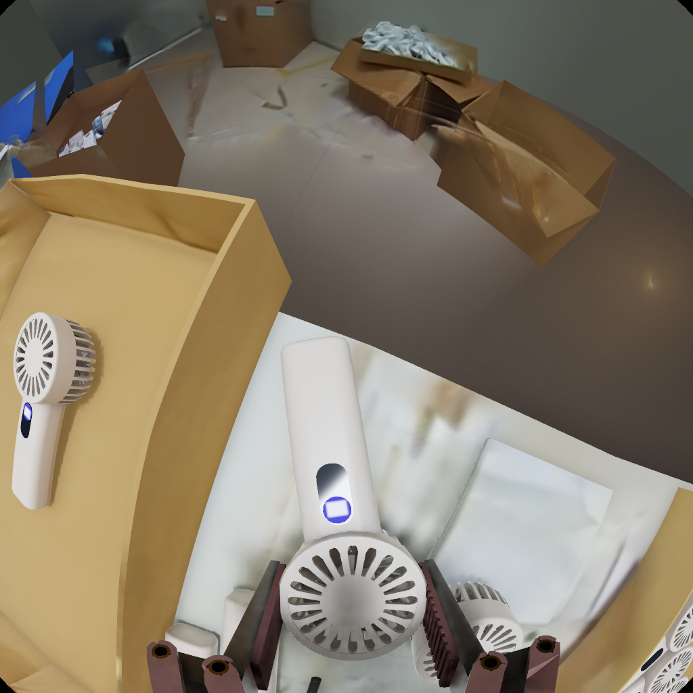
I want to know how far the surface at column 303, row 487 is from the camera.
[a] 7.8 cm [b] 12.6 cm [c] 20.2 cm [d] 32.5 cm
[b] 12.6 cm
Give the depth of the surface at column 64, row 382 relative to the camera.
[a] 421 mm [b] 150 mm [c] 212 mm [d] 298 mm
[b] 150 mm
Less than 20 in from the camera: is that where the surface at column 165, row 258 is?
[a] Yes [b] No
[a] Yes
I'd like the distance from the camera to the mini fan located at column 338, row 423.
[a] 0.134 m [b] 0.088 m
[a] 0.134 m
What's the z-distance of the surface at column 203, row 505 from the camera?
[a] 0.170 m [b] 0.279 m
[a] 0.170 m
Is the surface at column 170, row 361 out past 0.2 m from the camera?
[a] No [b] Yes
[a] No
